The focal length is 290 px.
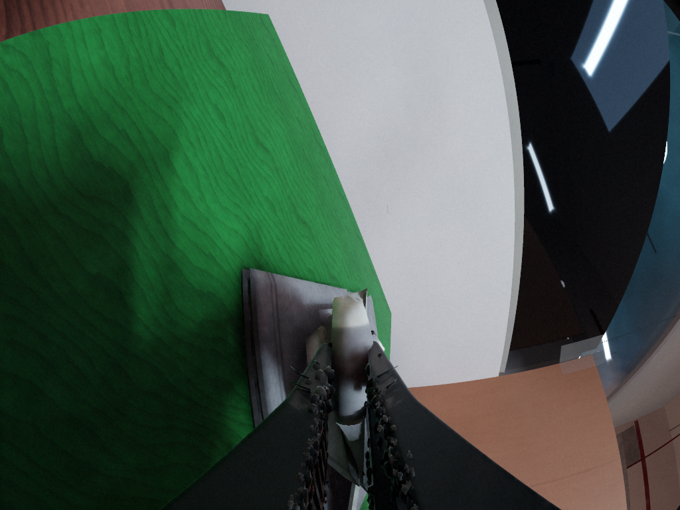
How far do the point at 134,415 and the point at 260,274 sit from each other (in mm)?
88

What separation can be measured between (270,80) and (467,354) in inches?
32.71

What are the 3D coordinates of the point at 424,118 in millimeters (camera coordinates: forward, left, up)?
(396, -126, 205)

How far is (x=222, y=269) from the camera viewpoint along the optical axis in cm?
12.5

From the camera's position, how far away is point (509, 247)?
1.695ft

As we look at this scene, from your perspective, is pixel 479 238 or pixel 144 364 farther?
pixel 479 238

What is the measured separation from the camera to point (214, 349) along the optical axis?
11.0cm

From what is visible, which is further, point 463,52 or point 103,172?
point 463,52

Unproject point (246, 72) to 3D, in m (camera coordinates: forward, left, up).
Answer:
(0.164, 0.063, 0.123)

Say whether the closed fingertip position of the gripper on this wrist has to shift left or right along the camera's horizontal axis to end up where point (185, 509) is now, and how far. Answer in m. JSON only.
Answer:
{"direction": "left", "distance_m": 0.023}

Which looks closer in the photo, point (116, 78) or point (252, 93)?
point (116, 78)

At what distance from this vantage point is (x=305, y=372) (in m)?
0.07

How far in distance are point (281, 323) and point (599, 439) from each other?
1030mm

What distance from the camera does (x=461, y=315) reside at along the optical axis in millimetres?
661

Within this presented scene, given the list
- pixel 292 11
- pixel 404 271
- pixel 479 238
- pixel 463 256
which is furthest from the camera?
pixel 404 271

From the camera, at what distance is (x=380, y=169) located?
46.3cm

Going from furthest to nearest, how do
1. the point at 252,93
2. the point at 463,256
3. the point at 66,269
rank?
1. the point at 463,256
2. the point at 252,93
3. the point at 66,269

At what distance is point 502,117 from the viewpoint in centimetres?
36.8

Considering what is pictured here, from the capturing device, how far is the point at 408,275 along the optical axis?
23.74 inches

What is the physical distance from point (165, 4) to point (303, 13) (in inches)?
7.67

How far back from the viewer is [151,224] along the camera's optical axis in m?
0.09

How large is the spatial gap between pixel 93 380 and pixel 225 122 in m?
0.14

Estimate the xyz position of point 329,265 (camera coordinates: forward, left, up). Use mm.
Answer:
(249, 9, -9)

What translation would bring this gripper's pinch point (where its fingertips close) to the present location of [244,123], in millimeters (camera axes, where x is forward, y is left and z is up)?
(65, 60, 112)

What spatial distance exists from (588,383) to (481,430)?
1.328 feet

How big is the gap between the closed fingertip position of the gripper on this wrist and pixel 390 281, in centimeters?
54.0

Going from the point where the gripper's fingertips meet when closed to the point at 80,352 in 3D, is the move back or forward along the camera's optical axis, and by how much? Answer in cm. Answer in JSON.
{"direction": "back", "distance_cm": 3.6}
